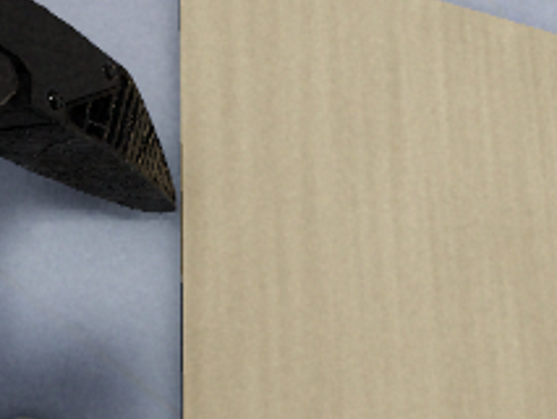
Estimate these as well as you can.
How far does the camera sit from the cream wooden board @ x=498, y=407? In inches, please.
approximately 8.2 inches
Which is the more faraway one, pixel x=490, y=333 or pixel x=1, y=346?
pixel x=490, y=333
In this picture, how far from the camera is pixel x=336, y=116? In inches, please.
approximately 8.7 inches
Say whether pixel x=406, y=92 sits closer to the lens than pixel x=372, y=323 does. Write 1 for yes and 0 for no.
0
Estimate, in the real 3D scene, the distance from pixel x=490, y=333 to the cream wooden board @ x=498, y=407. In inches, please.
approximately 1.3 inches
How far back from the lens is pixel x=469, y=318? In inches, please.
approximately 8.5 inches
